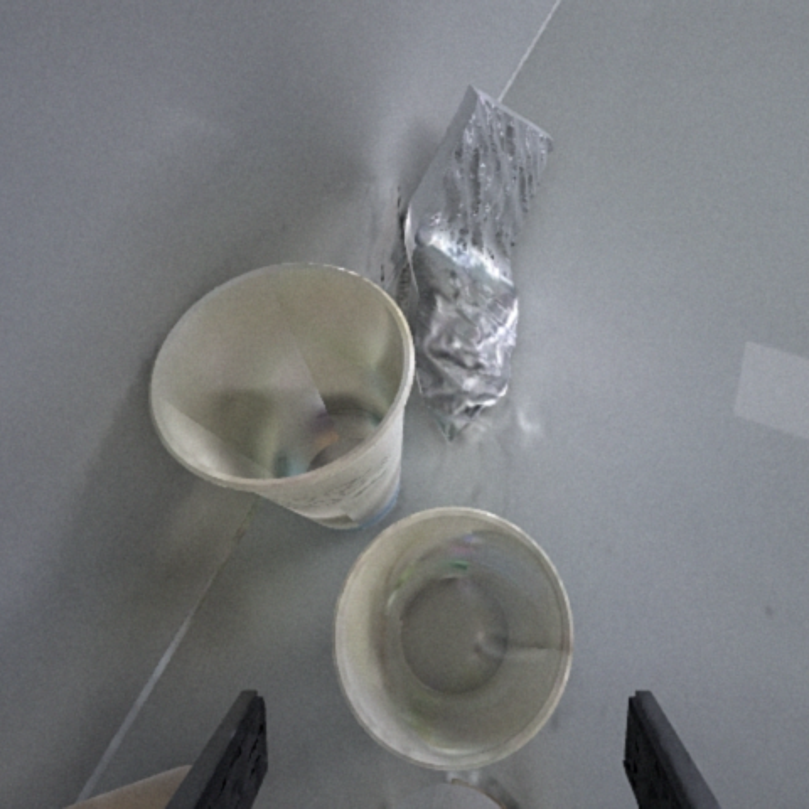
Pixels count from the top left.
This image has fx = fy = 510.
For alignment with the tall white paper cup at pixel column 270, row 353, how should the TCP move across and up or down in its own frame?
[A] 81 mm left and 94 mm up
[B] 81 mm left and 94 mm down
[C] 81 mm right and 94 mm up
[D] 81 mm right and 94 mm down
A
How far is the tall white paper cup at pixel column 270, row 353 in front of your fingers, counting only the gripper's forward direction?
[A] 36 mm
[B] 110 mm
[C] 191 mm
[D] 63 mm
B
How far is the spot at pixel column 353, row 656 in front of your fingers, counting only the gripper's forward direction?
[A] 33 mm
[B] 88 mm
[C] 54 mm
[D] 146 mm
C
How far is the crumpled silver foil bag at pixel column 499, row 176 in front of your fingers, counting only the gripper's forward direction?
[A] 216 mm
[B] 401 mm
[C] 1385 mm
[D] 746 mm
A
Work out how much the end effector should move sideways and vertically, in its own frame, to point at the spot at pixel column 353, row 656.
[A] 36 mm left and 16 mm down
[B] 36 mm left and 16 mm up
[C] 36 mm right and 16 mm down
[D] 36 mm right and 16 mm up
A
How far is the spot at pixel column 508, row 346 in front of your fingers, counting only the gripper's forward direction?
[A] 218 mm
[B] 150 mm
A
